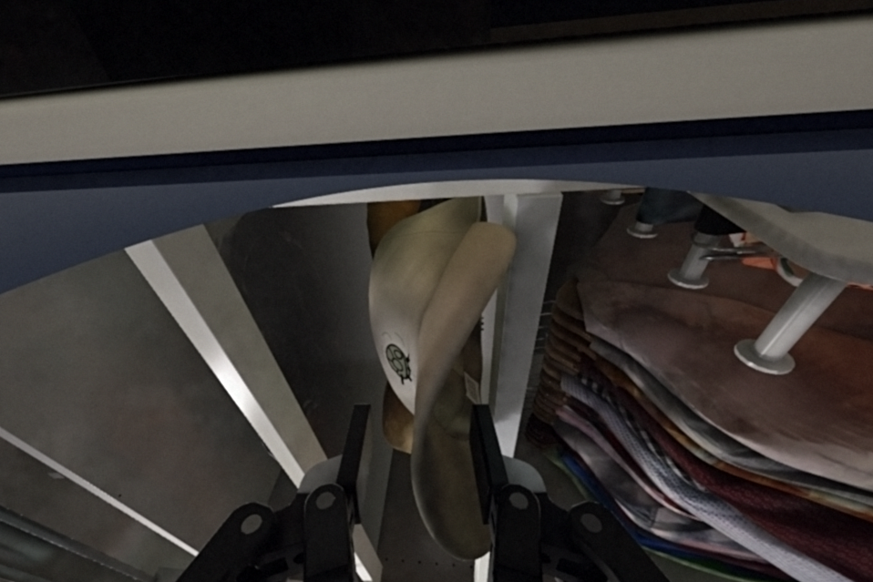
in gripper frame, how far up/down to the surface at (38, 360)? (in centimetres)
Shift 9.2 centimetres down.

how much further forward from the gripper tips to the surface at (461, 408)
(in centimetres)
Close to 10.6 centimetres.

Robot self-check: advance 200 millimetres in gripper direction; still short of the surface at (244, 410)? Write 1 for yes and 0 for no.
0

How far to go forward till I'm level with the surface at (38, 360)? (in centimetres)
Around 17.0 centimetres forward.

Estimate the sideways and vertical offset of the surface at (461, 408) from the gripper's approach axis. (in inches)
Aligning the claw with the surface at (461, 408) in the tool frame takes 1.4 inches right and 3.8 inches down.

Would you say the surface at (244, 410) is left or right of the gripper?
Left, that's it.

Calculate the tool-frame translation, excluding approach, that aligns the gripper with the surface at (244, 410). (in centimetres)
Move the gripper 13.4 centimetres left and 7.6 centimetres down.

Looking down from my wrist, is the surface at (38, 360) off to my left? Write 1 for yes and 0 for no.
1

